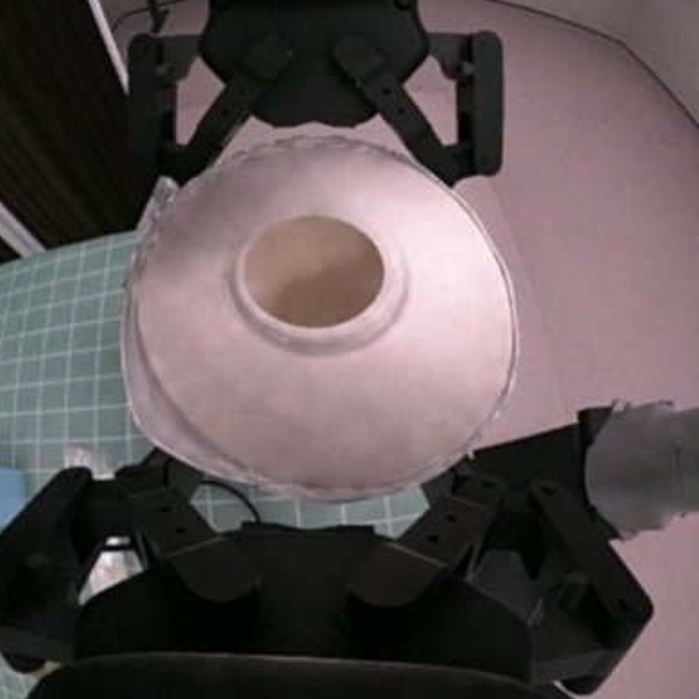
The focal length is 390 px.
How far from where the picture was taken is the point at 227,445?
0.282ft

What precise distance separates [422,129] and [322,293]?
0.077m

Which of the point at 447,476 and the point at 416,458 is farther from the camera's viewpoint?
the point at 447,476

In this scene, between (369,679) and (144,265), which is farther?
(144,265)

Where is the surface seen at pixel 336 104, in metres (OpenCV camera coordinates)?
(-0.002, -0.089, 0.120)

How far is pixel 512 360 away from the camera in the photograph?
0.104 m

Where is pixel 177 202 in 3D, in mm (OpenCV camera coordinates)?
(-59, -53, 119)

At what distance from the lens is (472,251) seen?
0.117m

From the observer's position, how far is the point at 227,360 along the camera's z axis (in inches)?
3.73

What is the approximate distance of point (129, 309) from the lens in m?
0.101

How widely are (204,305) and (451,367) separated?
2.72 inches

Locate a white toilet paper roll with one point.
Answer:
[365,349]

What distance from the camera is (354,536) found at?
78mm

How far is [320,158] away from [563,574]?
0.148 m

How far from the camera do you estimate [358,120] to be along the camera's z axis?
0.412 feet

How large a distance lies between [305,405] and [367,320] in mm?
29

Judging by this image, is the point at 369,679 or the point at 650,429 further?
the point at 650,429

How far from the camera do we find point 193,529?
0.066 m
